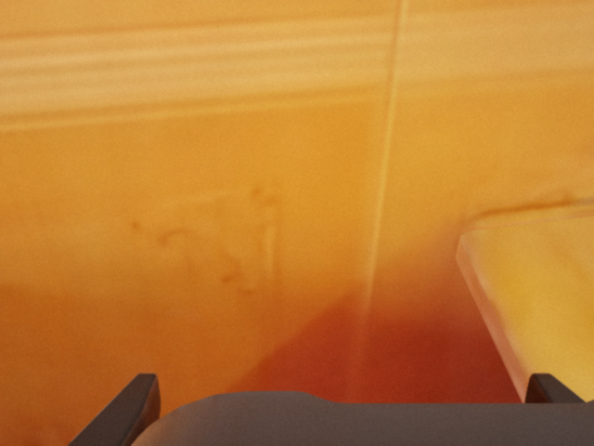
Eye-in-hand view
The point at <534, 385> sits 14.9 centimeters from the camera.
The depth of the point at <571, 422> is 4.0 centimeters.
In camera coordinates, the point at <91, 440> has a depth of 12.6 centimeters.
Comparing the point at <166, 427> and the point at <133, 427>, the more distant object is the point at <133, 427>.
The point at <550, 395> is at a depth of 14.1 centimeters.
